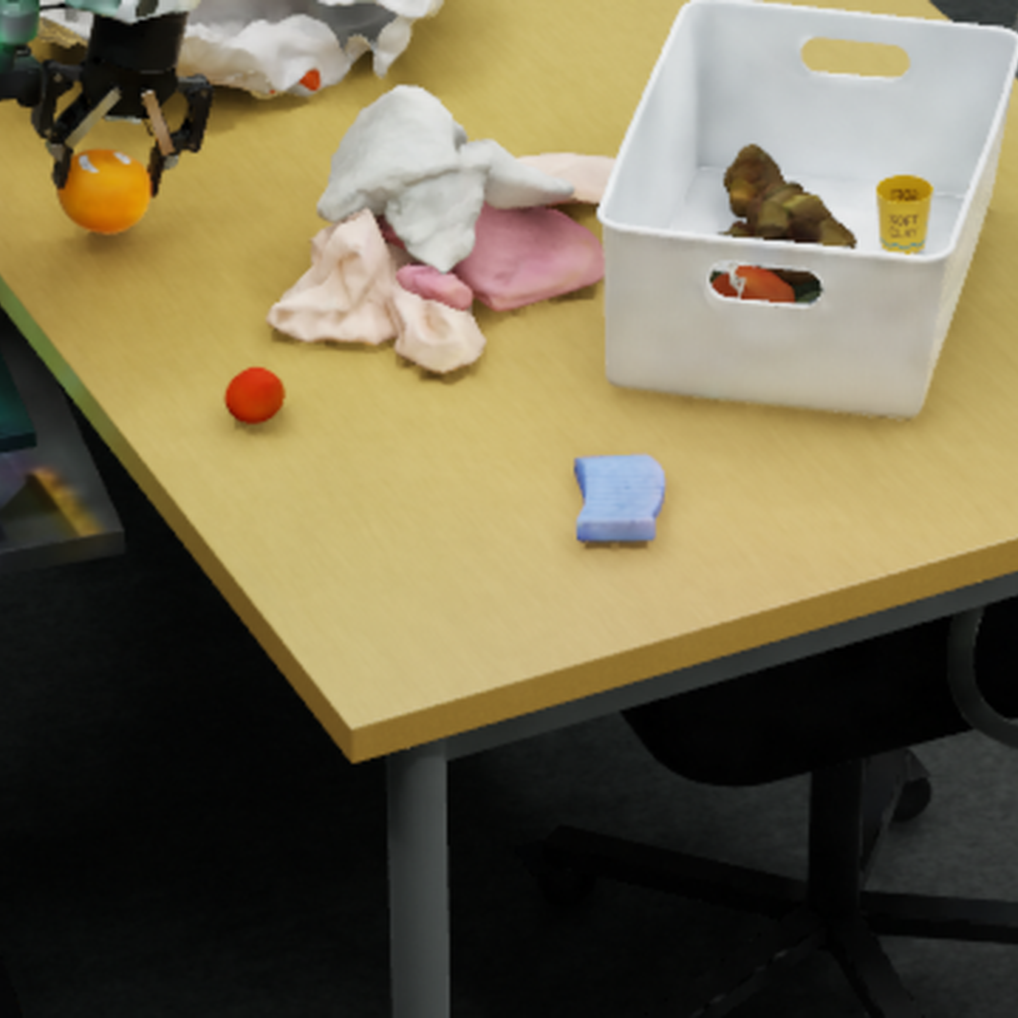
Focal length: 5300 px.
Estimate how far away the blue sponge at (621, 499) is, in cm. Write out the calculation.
Real size ≈ 6.1 cm
Opposite edges: (583, 499), (663, 499)
Size in the image = 663 − 583 = 80 px
Depth = focal length × real size ÷ size in the image = 5300 × 6.1 ÷ 80 = 404.1 cm
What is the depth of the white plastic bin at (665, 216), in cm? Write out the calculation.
Real size ≈ 30.0 cm
Opposite edges: (606, 186), (980, 226)
Size in the image = √((980 − 606)² + (226 − 186)²) = 376 px
Depth = focal length × real size ÷ size in the image = 5300 × 30.0 ÷ 376 = 422.9 cm
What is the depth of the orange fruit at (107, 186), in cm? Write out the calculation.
Real size ≈ 7.2 cm
Opposite edges: (87, 231), (123, 152)
Size in the image = √((123 − 87)² + (231 − 152)²) = 87 px
Depth = focal length × real size ÷ size in the image = 5300 × 7.2 ÷ 87 = 438.6 cm
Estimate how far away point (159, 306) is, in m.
4.293
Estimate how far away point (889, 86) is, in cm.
440.0
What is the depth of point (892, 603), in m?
3.994
